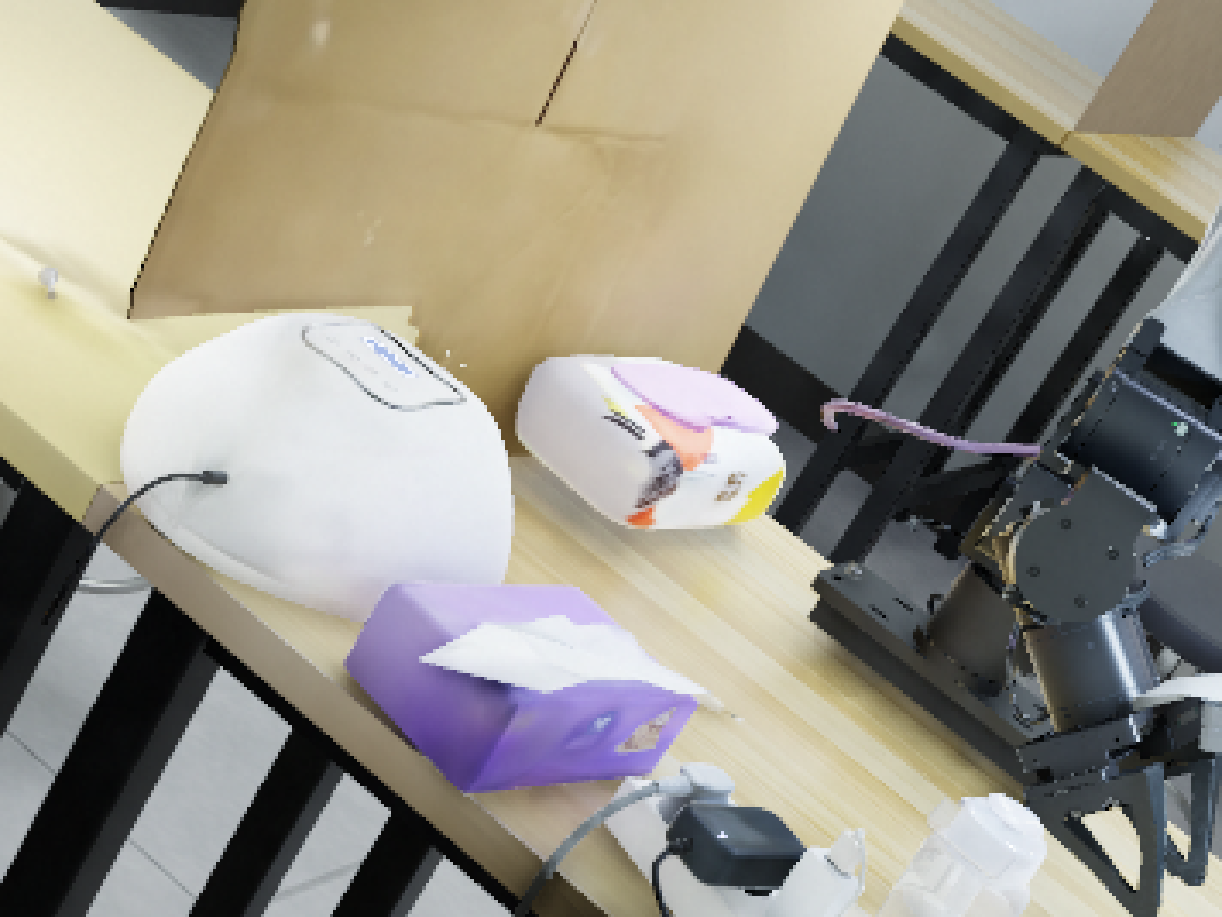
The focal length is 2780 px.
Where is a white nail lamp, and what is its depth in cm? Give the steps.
Position in the image: (410, 455)
Edge pixels: (123, 469), (507, 465)
Size in the image = √((507 − 123)² + (469 − 465)²) = 384 px
Physical size ≈ 20.6 cm
Depth = focal length × physical size / size in the image = 2780 × 20.6 / 384 = 149.1 cm
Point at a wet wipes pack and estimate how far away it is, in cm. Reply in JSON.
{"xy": [705, 431], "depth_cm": 170.7}
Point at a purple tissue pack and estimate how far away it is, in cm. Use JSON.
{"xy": [478, 698], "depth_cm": 132.4}
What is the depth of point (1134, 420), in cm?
137.3
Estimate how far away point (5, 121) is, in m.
1.781
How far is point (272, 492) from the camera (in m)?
1.399
